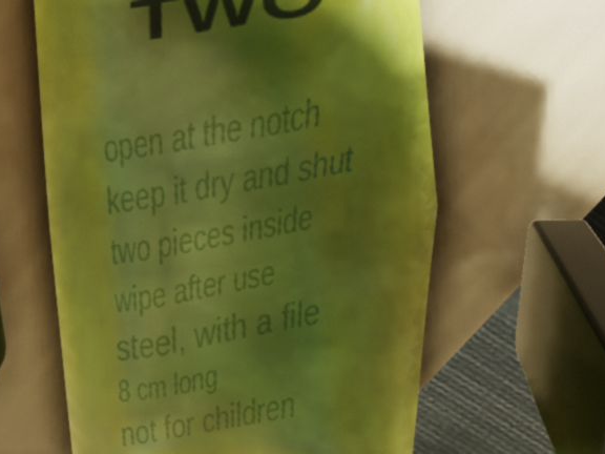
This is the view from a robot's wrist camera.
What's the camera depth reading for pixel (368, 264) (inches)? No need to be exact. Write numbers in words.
six inches
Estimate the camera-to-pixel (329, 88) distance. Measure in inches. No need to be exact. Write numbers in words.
five inches
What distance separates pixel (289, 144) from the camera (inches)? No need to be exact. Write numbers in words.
five inches
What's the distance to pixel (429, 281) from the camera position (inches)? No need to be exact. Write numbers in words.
six inches
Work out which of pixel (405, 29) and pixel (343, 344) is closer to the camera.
pixel (405, 29)
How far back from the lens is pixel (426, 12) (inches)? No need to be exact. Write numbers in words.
five inches
